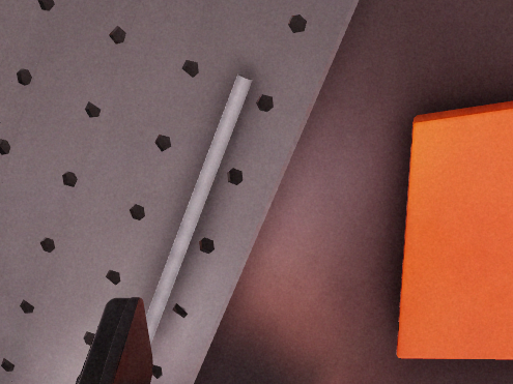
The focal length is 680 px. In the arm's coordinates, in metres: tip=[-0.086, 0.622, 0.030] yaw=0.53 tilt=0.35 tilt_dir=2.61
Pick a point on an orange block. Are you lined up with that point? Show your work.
Orange block: pixel (481, 275)
Going straight down, the gripper lands at: (369, 209)
Error right in the image ~ 0.034 m
Error up in the image ~ -0.014 m
Image right, in the arm's axes = (cos(yaw), sin(yaw)) = (cos(0.53), sin(0.53)) = (0.863, 0.506)
Image up, in the arm's axes = (-sin(yaw), cos(yaw)) = (-0.506, 0.863)
Move = error right * image right + error up * image up = 0.034 * (0.863, 0.506) + (-0.014) * (-0.506, 0.863) = (0.036, 0.005) m
Goal = tip + move = (-0.086, 0.622) + (0.036, 0.005) = (-0.050, 0.627) m
Distance to move = sqrt(0.036**2 + 0.005**2) = 0.036 m
Lined up (within 0.02 m)? 0.036 >= 0.02, so no
